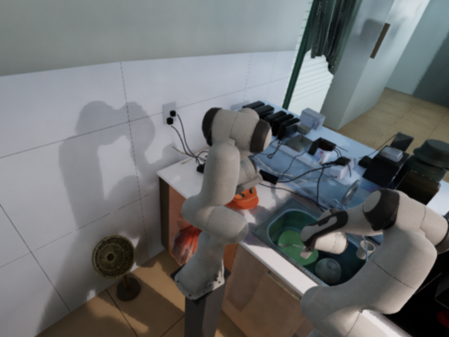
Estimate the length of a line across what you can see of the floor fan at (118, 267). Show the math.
Actual size ≈ 21.3 cm
Edges: (95, 271), (132, 266)
Size in pixels = sqrt((132 - 95)^2 + (271 - 266)^2) = 37 px
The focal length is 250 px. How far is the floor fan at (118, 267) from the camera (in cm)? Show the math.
Distance from the camera = focal length * actual size / size in pixels = 250 * 21.3 / 37 = 143.9 cm
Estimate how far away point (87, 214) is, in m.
1.400
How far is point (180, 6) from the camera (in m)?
1.176
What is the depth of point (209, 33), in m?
1.374
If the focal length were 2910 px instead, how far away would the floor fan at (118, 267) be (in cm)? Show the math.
Distance from the camera = focal length * actual size / size in pixels = 2910 * 21.3 / 37 = 1675.2 cm
